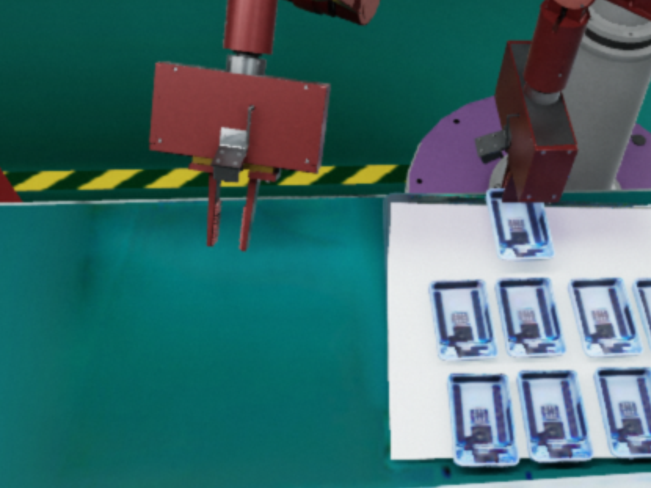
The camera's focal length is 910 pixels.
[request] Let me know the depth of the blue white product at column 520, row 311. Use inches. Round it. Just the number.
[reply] 39
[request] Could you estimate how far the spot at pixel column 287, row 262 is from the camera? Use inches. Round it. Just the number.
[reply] 41
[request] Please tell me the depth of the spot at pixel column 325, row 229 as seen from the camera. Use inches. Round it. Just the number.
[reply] 42
